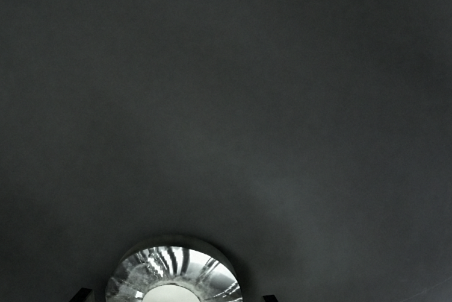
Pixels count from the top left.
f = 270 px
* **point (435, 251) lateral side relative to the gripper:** right
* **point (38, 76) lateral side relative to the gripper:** left
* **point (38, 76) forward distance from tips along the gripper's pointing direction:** 5 millimetres
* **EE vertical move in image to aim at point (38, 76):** up
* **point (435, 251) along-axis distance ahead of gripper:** 7 millimetres
